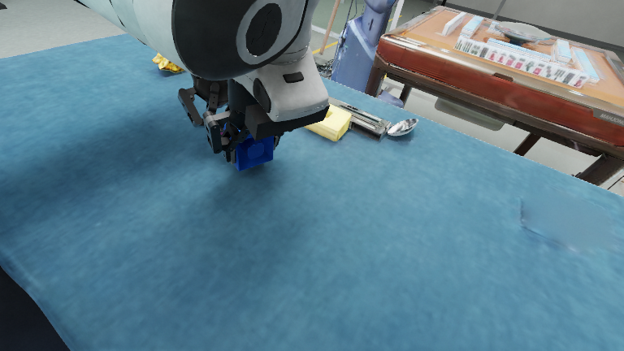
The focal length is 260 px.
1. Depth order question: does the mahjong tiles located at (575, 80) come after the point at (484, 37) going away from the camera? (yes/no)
No.
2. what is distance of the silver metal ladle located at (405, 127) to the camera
60.0 cm.
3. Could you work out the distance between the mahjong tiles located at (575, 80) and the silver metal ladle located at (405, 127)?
84.7 cm.
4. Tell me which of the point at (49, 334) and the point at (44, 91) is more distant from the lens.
The point at (44, 91).
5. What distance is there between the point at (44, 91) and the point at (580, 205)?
109.5 cm.
